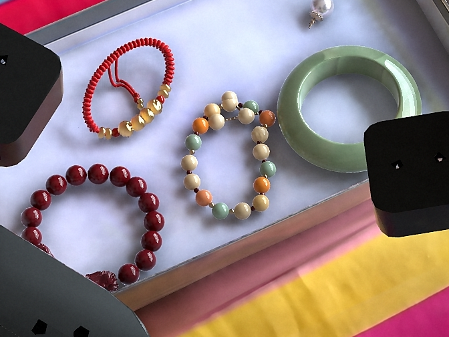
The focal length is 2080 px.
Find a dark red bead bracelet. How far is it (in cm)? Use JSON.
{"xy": [154, 219], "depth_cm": 117.6}
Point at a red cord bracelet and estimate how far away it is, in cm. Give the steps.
Position in the image: (153, 105)
Endpoints: (93, 132), (167, 44)
Size in the image = √((167 - 93)² + (132 - 44)²) = 115 px
True size ≈ 7.0 cm
Distance = focal length · true size / size in the image = 2080 · 7.0 / 115 = 126.6 cm
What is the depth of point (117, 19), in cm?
124.6
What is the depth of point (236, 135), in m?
1.217
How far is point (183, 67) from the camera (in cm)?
124.0
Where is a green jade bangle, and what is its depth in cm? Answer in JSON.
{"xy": [291, 126], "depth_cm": 120.0}
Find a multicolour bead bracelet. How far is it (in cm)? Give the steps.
Position in the image: (198, 127)
Endpoints: (186, 147), (274, 165)
Size in the image = √((274 - 186)² + (165 - 147)²) = 90 px
True size ≈ 5.3 cm
Distance = focal length · true size / size in the image = 2080 · 5.3 / 90 = 122.5 cm
